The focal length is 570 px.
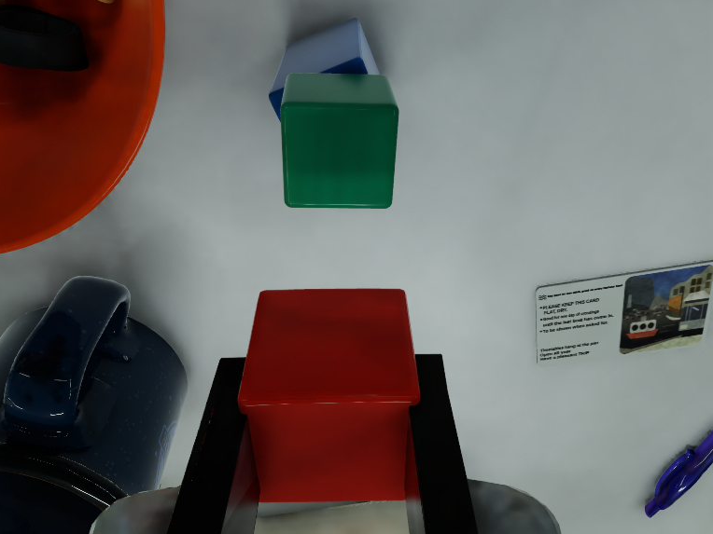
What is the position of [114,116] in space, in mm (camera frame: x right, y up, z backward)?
(-78, 48, -184)

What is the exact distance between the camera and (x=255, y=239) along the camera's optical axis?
26.3 cm

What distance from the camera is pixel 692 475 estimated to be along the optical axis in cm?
34.4

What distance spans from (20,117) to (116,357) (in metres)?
0.110

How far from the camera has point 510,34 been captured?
8.42 inches

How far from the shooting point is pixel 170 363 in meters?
0.289

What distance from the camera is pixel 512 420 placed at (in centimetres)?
33.3

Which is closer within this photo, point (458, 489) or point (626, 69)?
point (458, 489)

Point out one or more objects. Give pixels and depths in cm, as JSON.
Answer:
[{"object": "purple pen", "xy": [681, 471], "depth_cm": 34.9}, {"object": "small picture card", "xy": [623, 321], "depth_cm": 28.9}, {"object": "red cube", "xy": [298, 399], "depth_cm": 9.1}, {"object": "green cube", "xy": [325, 156], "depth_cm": 14.4}]

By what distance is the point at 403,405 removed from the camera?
9.2 centimetres

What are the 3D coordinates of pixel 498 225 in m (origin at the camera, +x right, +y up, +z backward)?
(0.065, 0.019, -0.260)

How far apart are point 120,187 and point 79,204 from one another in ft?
0.239

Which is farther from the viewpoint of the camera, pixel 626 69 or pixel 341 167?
pixel 626 69

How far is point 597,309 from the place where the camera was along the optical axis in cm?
28.5

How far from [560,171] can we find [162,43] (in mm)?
169

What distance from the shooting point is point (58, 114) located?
0.214 metres

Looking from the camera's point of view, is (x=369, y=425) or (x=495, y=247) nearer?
(x=369, y=425)

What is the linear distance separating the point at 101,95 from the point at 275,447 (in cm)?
15.6
